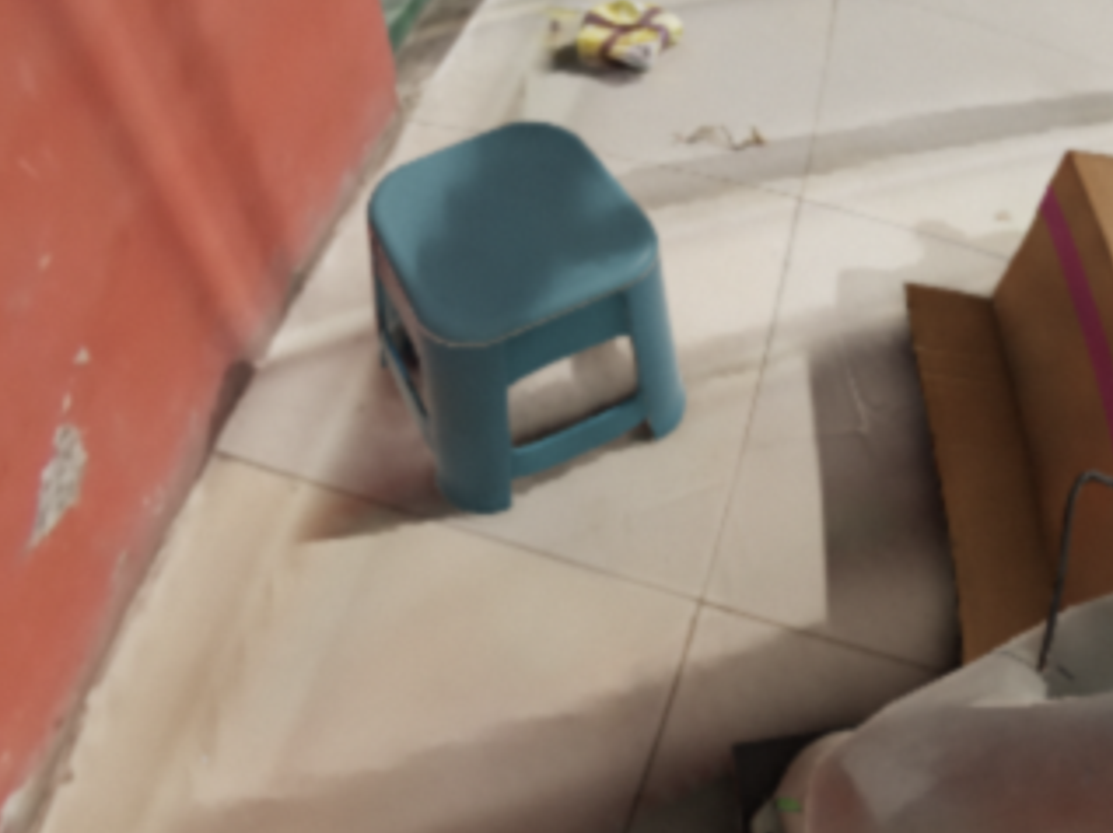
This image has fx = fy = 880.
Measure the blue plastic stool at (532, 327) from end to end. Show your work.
True size: about 35.1 cm
Edges: (450, 147), (589, 451)
Size in pixels = sqrt((589 - 450)^2 + (451 - 147)^2) = 334 px
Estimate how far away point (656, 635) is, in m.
0.887
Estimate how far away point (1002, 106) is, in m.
1.170
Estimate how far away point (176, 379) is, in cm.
94.9
